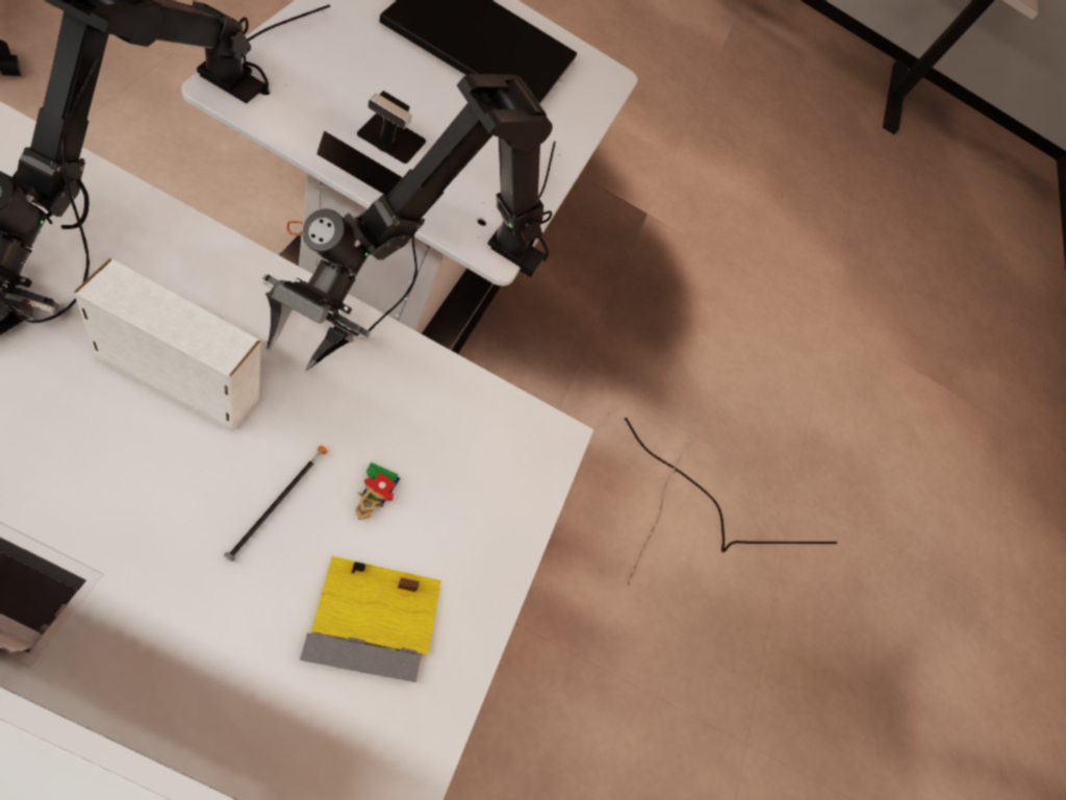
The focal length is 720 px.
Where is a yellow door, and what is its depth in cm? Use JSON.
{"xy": [383, 604], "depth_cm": 97.2}
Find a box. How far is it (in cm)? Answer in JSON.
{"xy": [161, 342], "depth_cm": 88.7}
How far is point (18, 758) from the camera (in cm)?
77.9
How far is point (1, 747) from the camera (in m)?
0.779
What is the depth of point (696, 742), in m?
1.812
